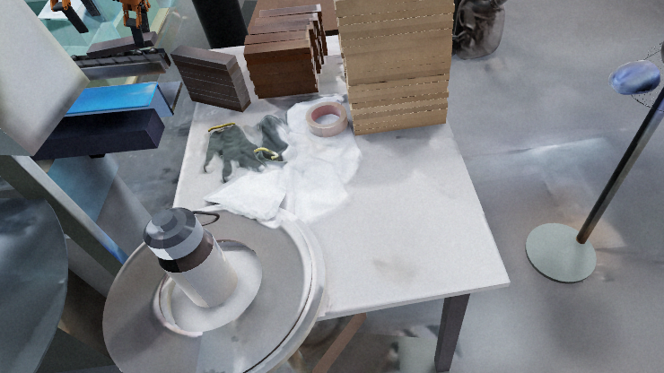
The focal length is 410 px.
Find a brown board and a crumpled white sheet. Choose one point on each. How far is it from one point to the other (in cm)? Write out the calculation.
Brown board: pixel (265, 29), depth: about 118.0 cm
Crumpled white sheet: pixel (323, 180), depth: about 99.8 cm
Difference in the image plane: about 47.7 cm
Depth difference = 118.0 - 99.8 = 18.2 cm
Total distance = sqrt(difference in the image plane^2 + depth difference^2) = sqrt(47.7^2 + 18.2^2) = 51.1 cm
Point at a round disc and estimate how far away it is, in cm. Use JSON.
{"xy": [131, 312], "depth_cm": 77.1}
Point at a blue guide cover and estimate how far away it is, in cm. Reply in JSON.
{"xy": [127, 99], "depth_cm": 103.9}
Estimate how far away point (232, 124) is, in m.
1.125
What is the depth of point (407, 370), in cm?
129.3
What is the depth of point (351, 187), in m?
0.985
